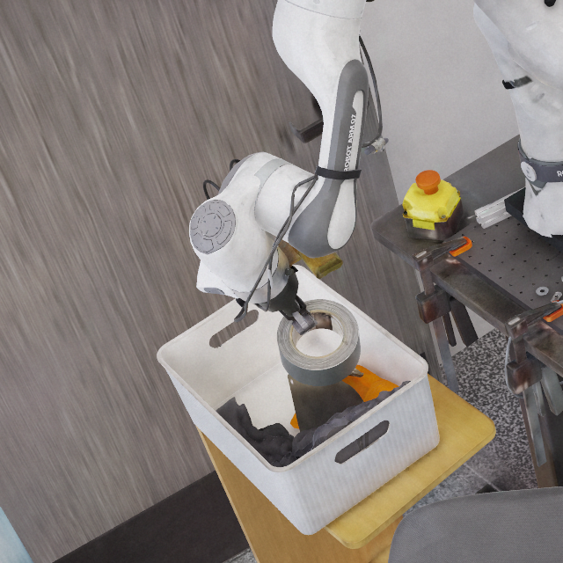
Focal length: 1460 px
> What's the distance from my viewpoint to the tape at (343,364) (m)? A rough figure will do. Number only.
2.1
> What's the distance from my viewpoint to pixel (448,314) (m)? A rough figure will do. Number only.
2.4
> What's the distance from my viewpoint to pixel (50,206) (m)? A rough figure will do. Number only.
2.4
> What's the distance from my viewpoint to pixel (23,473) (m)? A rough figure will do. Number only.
2.7
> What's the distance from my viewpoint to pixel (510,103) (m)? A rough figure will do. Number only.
3.1
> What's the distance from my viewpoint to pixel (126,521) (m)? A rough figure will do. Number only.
2.9
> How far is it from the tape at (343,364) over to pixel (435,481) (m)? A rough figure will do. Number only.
0.3
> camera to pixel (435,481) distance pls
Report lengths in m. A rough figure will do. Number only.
2.2
